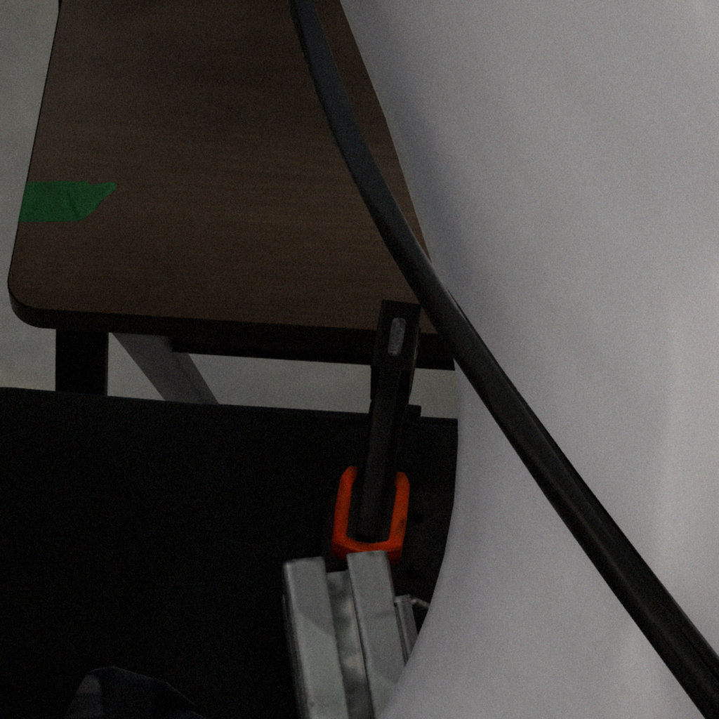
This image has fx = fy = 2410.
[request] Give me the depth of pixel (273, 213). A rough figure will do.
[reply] 1.10 metres
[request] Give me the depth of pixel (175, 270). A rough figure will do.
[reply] 1.08 metres
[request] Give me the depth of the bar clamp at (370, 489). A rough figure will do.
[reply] 0.93 metres
